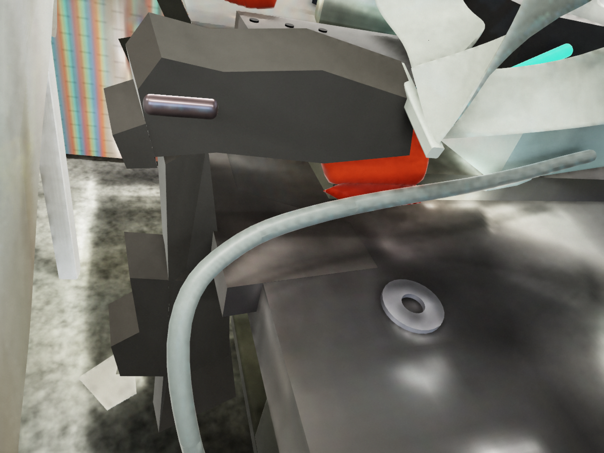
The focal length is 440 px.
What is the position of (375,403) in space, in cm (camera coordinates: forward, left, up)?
(11.5, -1.9, -4.6)

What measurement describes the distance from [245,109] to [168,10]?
0.747 feet

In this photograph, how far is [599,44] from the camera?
21.0cm

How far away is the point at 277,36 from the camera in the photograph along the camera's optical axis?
0.128 m

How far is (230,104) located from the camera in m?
0.127

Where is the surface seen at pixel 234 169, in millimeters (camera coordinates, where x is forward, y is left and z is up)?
(186, 28, 24)

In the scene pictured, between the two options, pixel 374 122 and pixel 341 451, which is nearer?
pixel 341 451

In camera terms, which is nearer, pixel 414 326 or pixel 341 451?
pixel 341 451

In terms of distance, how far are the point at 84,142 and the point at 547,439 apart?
56.90 inches

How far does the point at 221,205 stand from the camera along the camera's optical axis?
0.541 ft

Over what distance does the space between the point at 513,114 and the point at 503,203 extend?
0.266ft

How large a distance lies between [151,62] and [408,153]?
89mm

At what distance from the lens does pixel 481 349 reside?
0.451 ft

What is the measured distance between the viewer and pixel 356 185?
0.165 meters

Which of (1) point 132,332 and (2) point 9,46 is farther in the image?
(2) point 9,46

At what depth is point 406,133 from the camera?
150 mm

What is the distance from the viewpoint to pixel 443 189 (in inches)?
6.31
